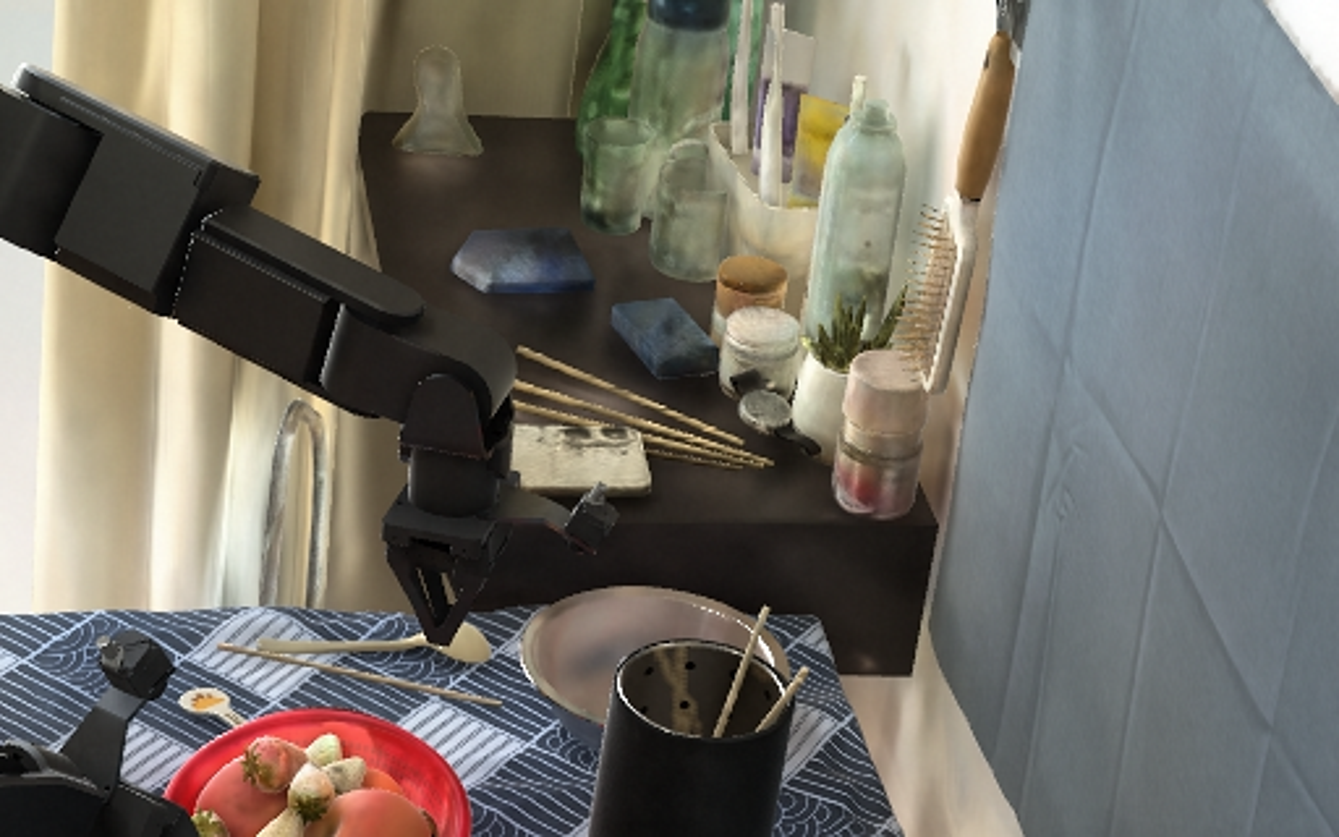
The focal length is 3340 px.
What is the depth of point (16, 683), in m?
2.166
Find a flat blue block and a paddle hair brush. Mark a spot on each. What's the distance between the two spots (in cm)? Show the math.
Flat blue block: at (508, 265), depth ≈ 259.5 cm
Paddle hair brush: at (948, 291), depth ≈ 225.1 cm
Difference in the image plane ≈ 31.5 cm
Depth difference = 259.5 - 225.1 = 34.4 cm
Total distance = √(difference in the image plane² + depth difference²) = √(31.5² + 34.4²) = 46.6 cm
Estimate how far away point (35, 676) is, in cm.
217.6
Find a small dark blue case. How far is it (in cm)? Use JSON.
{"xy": [670, 346], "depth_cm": 248.7}
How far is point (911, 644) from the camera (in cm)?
239.4
